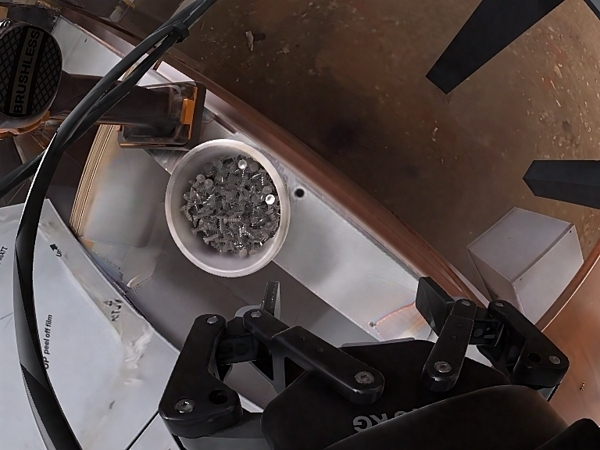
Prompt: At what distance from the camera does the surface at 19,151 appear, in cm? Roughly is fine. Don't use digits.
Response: Thirty-five centimetres

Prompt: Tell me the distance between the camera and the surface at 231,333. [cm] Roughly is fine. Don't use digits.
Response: Ten centimetres

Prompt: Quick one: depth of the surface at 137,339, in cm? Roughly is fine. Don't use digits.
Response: Twenty-seven centimetres

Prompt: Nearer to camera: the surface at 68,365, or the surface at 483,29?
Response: The surface at 68,365

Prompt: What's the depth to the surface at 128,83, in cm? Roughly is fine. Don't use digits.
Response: Seven centimetres

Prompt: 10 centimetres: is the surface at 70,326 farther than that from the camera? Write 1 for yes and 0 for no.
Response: 1

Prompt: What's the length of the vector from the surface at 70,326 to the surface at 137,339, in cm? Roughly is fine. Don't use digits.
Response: Nine centimetres

